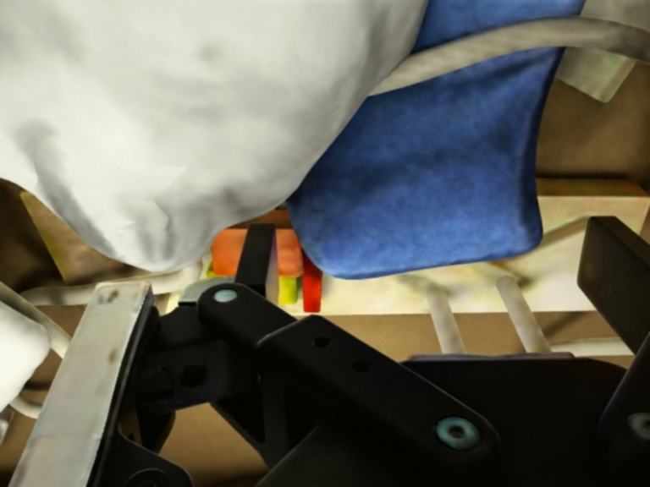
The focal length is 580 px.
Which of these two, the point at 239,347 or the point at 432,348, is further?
the point at 432,348

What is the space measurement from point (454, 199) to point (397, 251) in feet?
0.072

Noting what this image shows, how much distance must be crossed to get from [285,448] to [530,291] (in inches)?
5.57

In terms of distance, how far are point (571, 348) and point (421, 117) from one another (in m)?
0.131

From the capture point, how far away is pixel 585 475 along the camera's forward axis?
0.078 m

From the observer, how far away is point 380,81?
0.126 meters

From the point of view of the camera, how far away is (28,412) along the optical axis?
23.5cm

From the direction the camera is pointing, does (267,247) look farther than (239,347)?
Yes

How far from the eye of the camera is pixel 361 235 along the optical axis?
15.9 centimetres

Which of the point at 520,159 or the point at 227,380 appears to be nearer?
the point at 227,380

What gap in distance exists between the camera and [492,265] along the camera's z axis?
20.8cm

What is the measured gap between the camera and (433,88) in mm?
136

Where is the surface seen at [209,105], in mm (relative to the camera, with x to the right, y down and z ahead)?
(-22, -27, 113)

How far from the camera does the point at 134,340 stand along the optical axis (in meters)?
0.102

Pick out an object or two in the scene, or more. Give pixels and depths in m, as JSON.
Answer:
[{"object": "white cable", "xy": [470, 48], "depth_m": 0.125}]

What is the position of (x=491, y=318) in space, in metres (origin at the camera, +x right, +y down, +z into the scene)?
(0.069, 0.031, 0.241)

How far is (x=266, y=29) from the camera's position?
0.099 m

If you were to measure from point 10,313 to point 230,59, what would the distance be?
10.1cm
